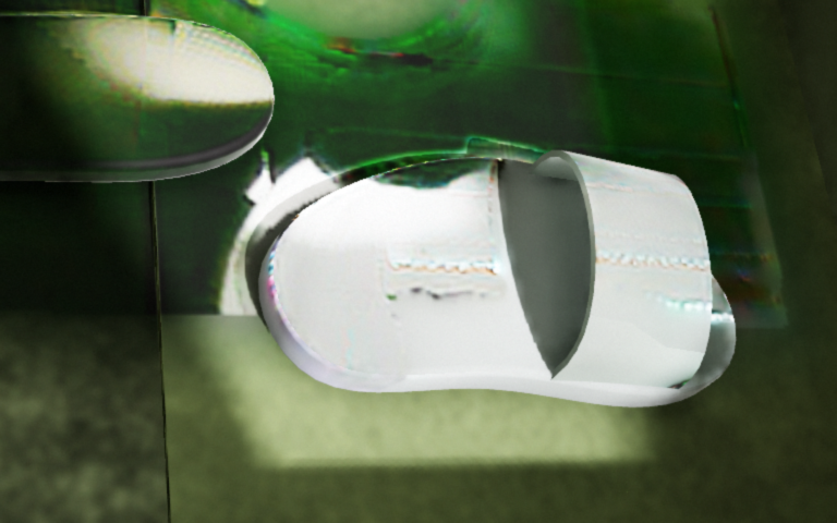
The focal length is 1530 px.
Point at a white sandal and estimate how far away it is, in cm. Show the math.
Location: (577, 319)
Endpoints: (264, 259), (719, 286)
Span in the image = √((719 − 264)² + (286 − 259)²) = 456 px
Real span ≈ 18.7 cm
Distance = focal length × real span ÷ span in the image = 1530 × 18.7 ÷ 456 = 62.7 cm
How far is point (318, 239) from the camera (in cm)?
61.1
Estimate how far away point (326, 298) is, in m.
0.60
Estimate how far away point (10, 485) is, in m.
0.55
